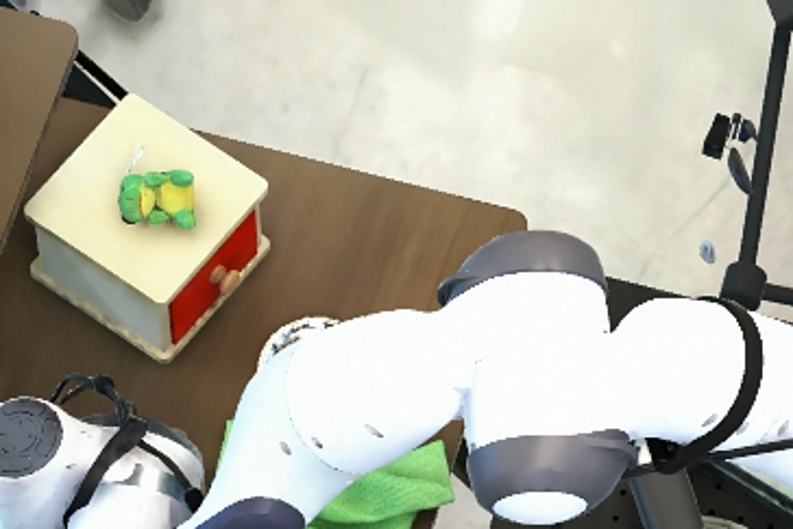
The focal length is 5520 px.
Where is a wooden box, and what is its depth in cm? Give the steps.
Position in the image: (157, 284)
Opposite edges: (58, 168), (236, 287)
Apparent size = sqrt((236 - 58)^2 + (287 - 168)^2) = 214 px
True size ≈ 17.9 cm
Depth = focal length * true size / apparent size = 5520 * 17.9 / 214 = 461.7 cm
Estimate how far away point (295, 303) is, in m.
4.710
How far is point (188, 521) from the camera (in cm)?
410.7
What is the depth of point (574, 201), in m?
5.596
